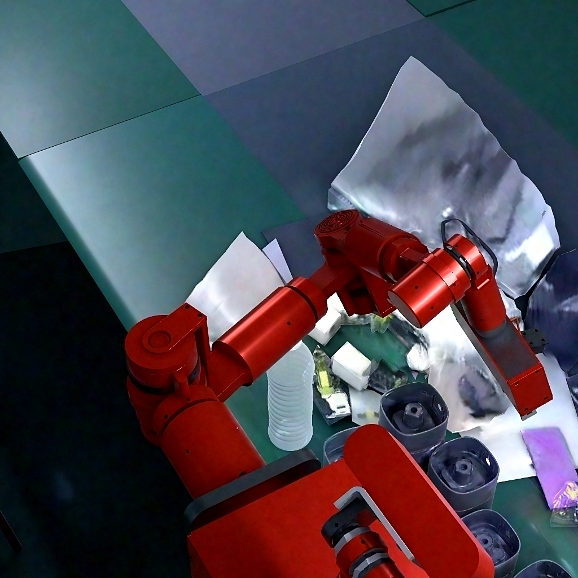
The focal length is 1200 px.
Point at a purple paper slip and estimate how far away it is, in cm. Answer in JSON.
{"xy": [548, 449], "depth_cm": 174.5}
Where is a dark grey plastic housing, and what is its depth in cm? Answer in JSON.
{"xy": [467, 459], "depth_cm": 162.1}
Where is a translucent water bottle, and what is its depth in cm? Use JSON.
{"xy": [287, 422], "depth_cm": 169.5}
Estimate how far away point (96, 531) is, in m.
2.513
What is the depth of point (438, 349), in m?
1.795
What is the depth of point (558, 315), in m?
1.881
